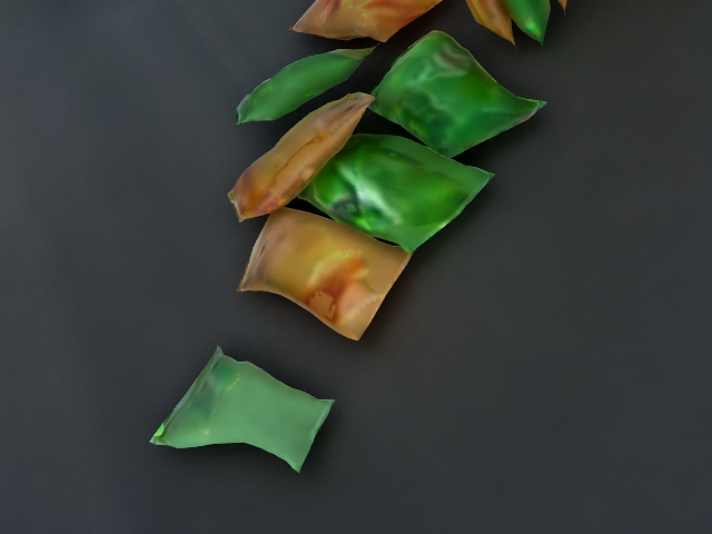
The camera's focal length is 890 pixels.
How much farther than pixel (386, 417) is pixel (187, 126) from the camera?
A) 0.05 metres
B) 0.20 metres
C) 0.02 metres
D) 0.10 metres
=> D
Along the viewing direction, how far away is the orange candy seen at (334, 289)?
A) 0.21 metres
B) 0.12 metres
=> A
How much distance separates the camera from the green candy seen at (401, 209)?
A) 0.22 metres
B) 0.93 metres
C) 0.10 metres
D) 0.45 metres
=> A
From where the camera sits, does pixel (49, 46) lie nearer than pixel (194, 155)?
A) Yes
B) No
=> B
